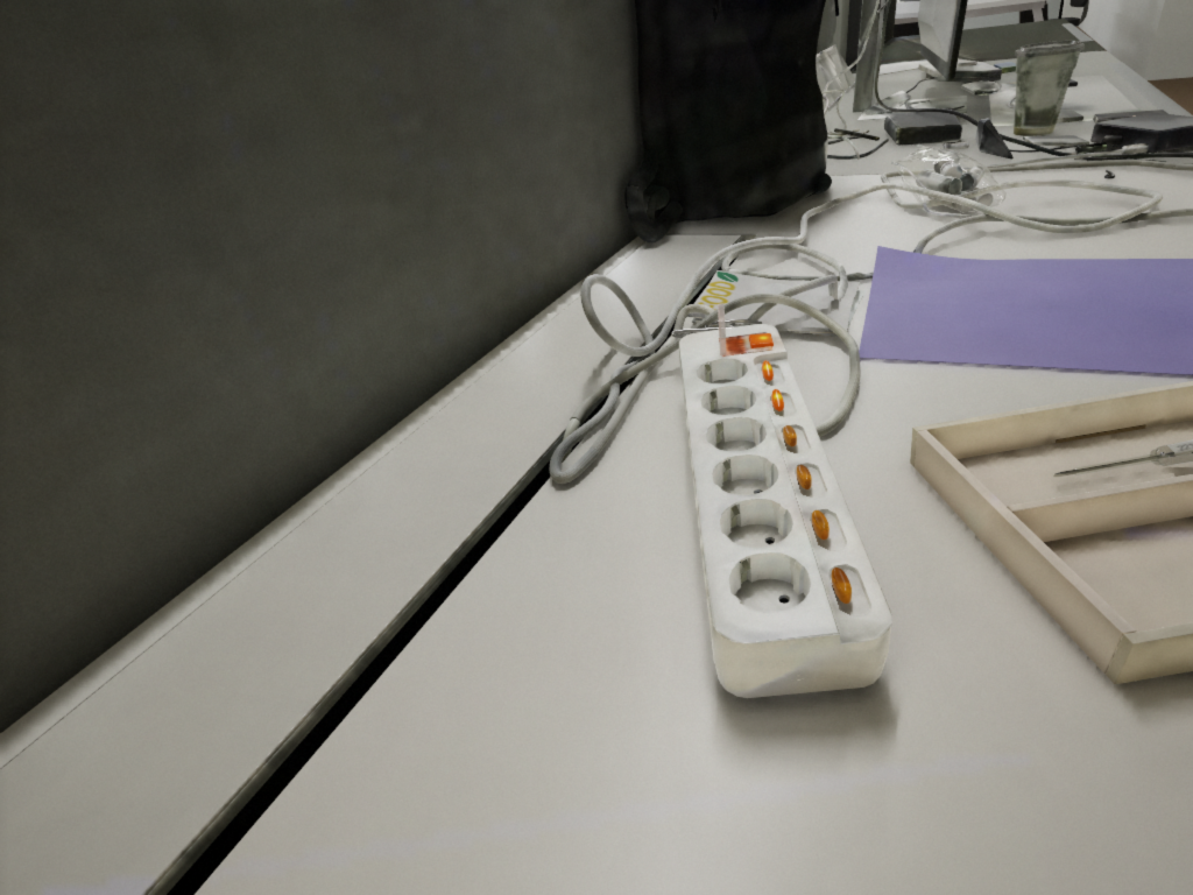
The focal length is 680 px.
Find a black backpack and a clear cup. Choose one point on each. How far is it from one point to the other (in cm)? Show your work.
Black backpack: at (714, 110), depth ≈ 90.3 cm
Clear cup: at (1037, 75), depth ≈ 116.8 cm
Difference across the image ≈ 63.1 cm
Depth difference = 116.8 - 90.3 = 26.5 cm
Total distance = sqrt(difference across the image^2 + depth difference^2) = sqrt(63.1^2 + 26.5^2) = 68.4 cm
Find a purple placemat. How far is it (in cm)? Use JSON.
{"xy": [1036, 332], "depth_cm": 58.2}
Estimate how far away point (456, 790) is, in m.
0.296
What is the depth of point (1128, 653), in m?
0.287
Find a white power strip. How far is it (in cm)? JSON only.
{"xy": [773, 594], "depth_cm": 33.2}
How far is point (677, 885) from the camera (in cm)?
25.3
